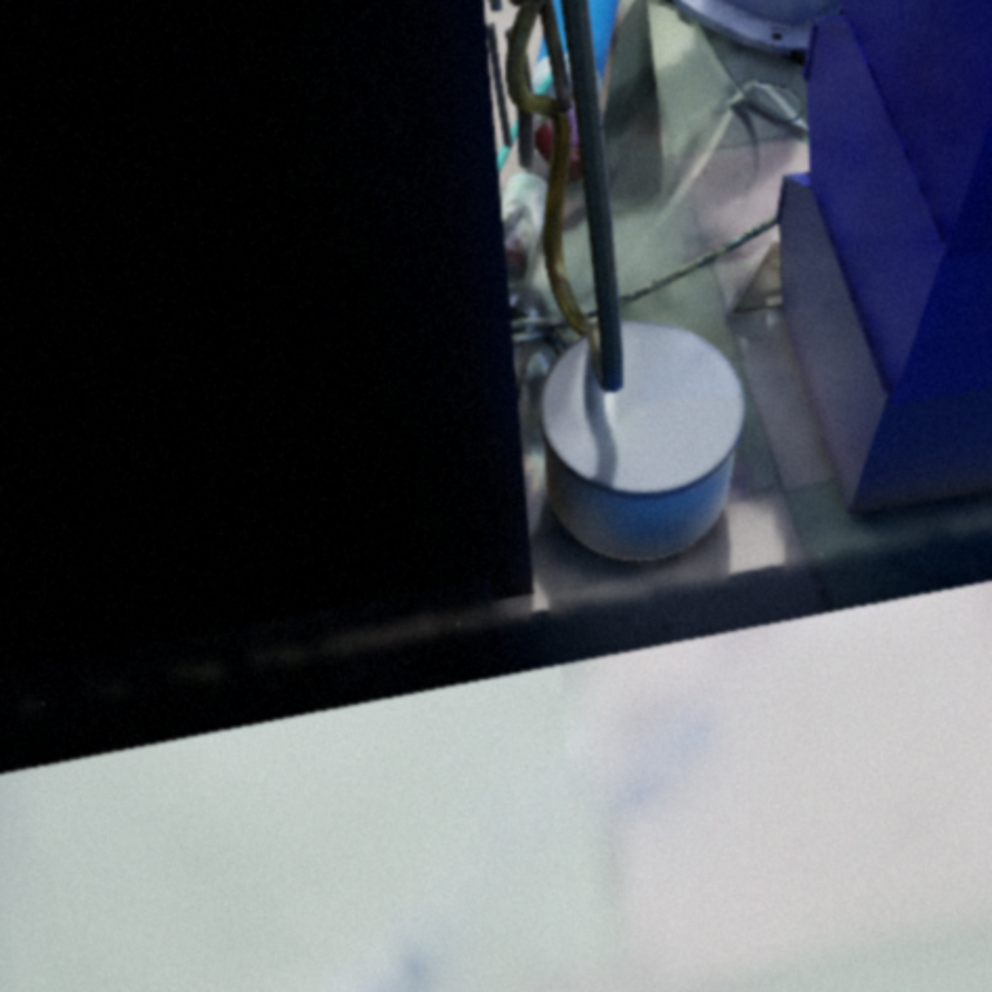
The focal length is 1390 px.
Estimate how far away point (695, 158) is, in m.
1.036
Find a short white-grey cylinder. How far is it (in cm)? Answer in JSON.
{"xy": [628, 468], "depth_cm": 79.4}
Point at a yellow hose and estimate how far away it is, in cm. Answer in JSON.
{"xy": [607, 338], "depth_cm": 73.5}
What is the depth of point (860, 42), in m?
0.715
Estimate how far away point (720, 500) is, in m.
0.852
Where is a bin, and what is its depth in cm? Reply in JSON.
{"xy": [928, 326], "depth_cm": 70.8}
